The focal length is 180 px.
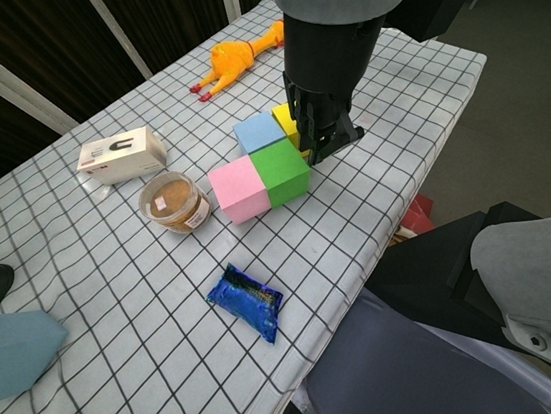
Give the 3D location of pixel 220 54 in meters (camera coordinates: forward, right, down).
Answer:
(0.421, -0.129, -0.358)

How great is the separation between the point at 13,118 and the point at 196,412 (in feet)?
2.708

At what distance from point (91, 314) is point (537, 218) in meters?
0.663

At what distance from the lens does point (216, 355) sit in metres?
0.237

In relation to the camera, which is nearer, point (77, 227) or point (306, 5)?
point (306, 5)

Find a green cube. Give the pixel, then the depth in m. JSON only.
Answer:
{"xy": [285, 187], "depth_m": 0.268}

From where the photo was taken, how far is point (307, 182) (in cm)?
29.0

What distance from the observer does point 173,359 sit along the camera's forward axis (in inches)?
9.42

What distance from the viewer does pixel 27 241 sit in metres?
0.331

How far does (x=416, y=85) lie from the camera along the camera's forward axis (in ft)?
1.337

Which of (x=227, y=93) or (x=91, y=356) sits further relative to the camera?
(x=227, y=93)

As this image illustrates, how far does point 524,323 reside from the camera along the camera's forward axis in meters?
0.204

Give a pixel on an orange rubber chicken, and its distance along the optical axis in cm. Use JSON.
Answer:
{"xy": [229, 62], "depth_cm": 42.9}

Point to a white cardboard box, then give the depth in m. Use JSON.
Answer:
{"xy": [138, 149], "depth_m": 0.320}

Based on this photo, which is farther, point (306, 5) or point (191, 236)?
point (191, 236)

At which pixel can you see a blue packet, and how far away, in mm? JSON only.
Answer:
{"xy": [247, 306], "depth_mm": 231}

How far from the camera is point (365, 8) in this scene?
102mm

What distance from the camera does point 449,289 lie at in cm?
25.3

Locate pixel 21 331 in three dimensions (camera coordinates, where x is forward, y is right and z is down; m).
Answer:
(0.228, -0.325, 0.159)

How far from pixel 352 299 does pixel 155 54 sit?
3.841ft

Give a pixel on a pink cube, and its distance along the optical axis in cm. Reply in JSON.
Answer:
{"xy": [240, 189], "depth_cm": 25.5}

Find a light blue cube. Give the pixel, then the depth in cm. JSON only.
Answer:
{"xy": [266, 130], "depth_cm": 29.7}

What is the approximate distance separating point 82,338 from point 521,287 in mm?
560
